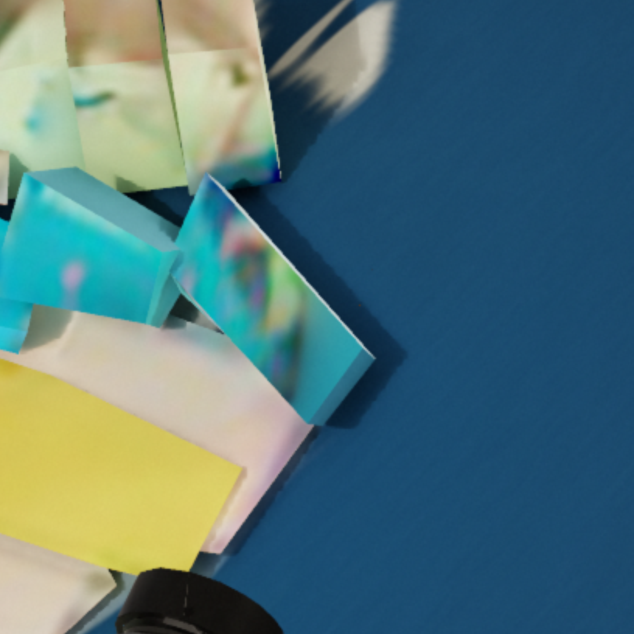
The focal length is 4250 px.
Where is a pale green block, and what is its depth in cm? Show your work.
Position in the image: (202, 27)
Edges: (172, 86), (265, 72)
Span in the image = √((265 - 172)² + (86 - 72)²) = 94 px
Physical span ≈ 4.2 cm
Distance = focal length · physical span / span in the image = 4250 · 4.2 / 94 = 189.9 cm
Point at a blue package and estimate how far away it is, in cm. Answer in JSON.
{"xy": [283, 322], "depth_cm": 185.0}
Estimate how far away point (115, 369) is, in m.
1.874
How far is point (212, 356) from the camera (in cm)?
187.9
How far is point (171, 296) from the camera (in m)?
1.892
